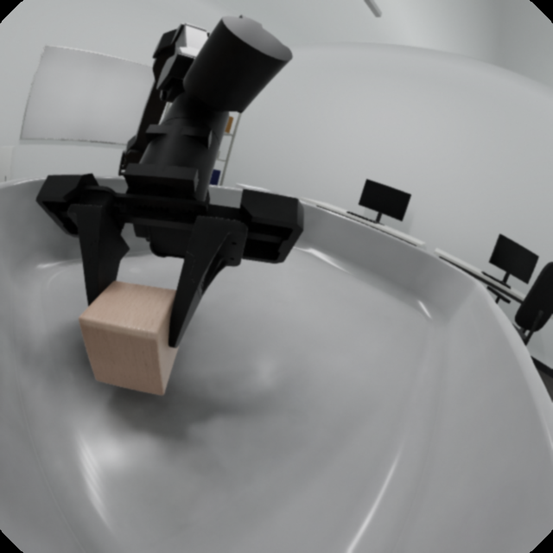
ok so point x=148, y=256 and point x=98, y=308, which one is further away from the camera in this shot
The farther one is point x=148, y=256.

ok so point x=295, y=289 and the wooden cube at x=126, y=337, which one is further away from the camera in this shot
The farther one is point x=295, y=289.

ok so point x=164, y=222 and point x=394, y=358, which one is further away from the camera in this shot
The farther one is point x=394, y=358.

ok so point x=394, y=268 and point x=22, y=350, which one is further away from the camera in this shot
The farther one is point x=394, y=268.

